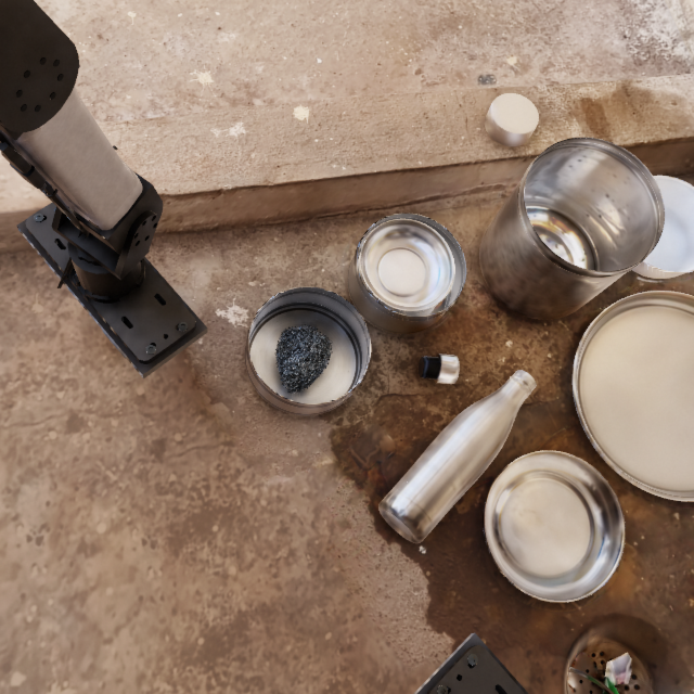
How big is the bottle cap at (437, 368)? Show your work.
Physical size ≈ 5.1 cm
Endpoints: (418, 368), (459, 368)
Apparent size = 459 - 418 = 41 px
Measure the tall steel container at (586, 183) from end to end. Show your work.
Physical size ≈ 24.0 cm
Endpoints: (498, 300), (639, 159)
Apparent size = √((639 - 498)² + (300 - 159)²) = 199 px
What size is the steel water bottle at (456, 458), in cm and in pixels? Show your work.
Physical size ≈ 25.4 cm
Endpoints: (393, 529), (530, 375)
Apparent size = √((530 - 393)² + (529 - 375)²) = 206 px
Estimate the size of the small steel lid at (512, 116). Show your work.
Physical size ≈ 6.9 cm
Endpoints: (500, 143), (523, 96)
Apparent size = √((523 - 500)² + (143 - 96)²) = 52 px
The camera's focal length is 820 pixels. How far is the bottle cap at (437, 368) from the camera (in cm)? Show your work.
Distance = focal length × physical size / apparent size = 820 × 5.1 / 41 = 102.0 cm
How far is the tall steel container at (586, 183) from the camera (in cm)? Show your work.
Distance = focal length × physical size / apparent size = 820 × 24.0 / 199 = 98.9 cm
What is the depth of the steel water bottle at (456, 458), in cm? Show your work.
Distance = focal length × physical size / apparent size = 820 × 25.4 / 206 = 101.1 cm
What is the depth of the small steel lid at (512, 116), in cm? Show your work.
Distance = focal length × physical size / apparent size = 820 × 6.9 / 52 = 108.8 cm
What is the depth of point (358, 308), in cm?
103.3
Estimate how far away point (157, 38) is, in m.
1.195
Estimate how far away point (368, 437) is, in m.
1.001
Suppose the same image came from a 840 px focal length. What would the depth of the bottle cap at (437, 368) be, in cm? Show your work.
Distance = focal length × physical size / apparent size = 840 × 5.1 / 41 = 104.5 cm
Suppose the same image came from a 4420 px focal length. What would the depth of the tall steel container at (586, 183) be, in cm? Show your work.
Distance = focal length × physical size / apparent size = 4420 × 24.0 / 199 = 533.1 cm
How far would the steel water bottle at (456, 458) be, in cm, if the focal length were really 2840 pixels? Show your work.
Distance = focal length × physical size / apparent size = 2840 × 25.4 / 206 = 350.2 cm
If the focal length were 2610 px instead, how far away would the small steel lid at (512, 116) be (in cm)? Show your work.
Distance = focal length × physical size / apparent size = 2610 × 6.9 / 52 = 346.3 cm
